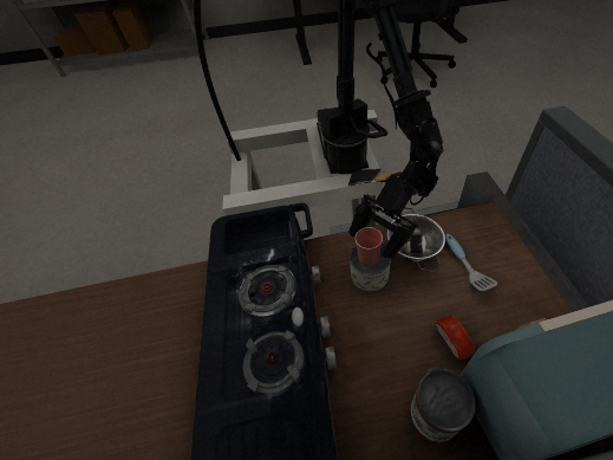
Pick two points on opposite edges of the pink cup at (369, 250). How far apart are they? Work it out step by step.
Actual size ~ 6.0 cm
Edges: (369, 227), (369, 266)
Size in the image = 266 - 227 = 39 px
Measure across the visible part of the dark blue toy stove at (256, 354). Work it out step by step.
Actual size ~ 17.8 cm
Edges: (199, 354), (334, 354)
Size in the image = 334 - 199 = 135 px
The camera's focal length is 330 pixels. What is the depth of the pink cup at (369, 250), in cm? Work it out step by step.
Depth = focal length * actual size / size in the image = 330 * 6.0 / 39 = 50.8 cm
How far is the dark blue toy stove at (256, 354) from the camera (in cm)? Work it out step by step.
Depth = focal length * actual size / size in the image = 330 * 17.8 / 135 = 43.5 cm
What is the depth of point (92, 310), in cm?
53.6
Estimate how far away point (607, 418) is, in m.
0.275
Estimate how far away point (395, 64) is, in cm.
46.0
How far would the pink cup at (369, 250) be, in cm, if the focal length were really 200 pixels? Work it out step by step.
Depth = focal length * actual size / size in the image = 200 * 6.0 / 39 = 30.8 cm
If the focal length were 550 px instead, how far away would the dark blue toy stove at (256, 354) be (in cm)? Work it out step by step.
Depth = focal length * actual size / size in the image = 550 * 17.8 / 135 = 72.5 cm
